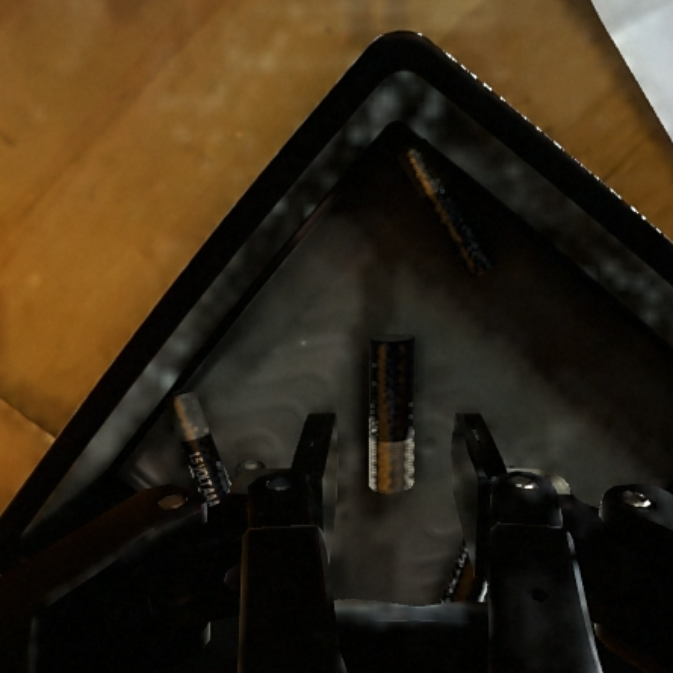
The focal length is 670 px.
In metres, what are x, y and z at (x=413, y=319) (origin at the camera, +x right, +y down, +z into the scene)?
(0.024, -0.005, 0.204)

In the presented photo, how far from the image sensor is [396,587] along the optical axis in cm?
22.6

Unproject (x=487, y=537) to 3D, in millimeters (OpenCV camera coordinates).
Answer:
(29, 39, 130)

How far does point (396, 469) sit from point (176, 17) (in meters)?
0.146

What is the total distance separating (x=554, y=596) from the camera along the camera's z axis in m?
0.085

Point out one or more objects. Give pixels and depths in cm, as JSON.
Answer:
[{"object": "battery", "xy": [401, 362], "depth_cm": 19.7}]

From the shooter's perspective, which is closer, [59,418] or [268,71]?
[268,71]

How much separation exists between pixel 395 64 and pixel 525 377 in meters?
0.106

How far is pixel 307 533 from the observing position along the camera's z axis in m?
0.101

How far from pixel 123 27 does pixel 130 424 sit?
0.114 meters

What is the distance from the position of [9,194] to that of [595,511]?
18.4cm

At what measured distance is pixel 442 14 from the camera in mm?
185

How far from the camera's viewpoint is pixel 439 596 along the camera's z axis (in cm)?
22.6

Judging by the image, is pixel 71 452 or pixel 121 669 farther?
pixel 71 452

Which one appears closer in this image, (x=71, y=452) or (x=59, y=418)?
(x=71, y=452)

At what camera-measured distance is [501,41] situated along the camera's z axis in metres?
0.188

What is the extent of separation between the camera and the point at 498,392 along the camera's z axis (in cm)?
20.7

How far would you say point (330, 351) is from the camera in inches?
8.23
